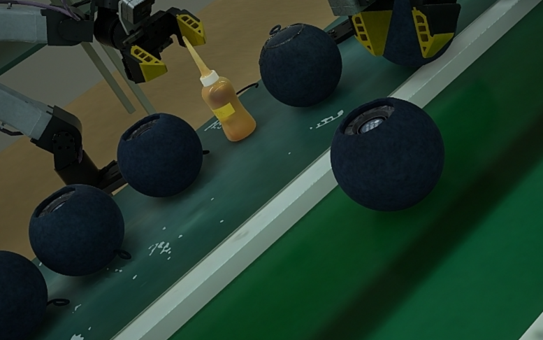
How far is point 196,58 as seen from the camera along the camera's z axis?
1129 millimetres

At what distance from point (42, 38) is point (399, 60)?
58.7 centimetres

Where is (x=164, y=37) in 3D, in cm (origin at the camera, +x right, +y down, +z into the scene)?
(-17.9, -22.2, 121.7)

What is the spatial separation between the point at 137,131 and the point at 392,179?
0.500 metres

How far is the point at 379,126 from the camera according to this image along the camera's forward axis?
0.772 metres

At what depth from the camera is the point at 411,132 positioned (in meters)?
0.768

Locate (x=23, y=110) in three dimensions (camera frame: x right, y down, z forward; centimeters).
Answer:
(-42.1, -10.2, 124.4)

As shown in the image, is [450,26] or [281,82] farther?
[281,82]

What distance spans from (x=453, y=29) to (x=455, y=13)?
0.059 feet

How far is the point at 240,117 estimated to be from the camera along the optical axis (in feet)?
3.808

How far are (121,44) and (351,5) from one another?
19.17 inches

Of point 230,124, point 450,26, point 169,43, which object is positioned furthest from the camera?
point 169,43

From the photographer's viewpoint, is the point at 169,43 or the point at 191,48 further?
the point at 169,43

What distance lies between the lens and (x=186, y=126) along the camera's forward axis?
1.108 meters

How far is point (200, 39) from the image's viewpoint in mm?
1178

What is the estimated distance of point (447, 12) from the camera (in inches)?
32.75

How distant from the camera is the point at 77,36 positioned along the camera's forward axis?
120.6 cm
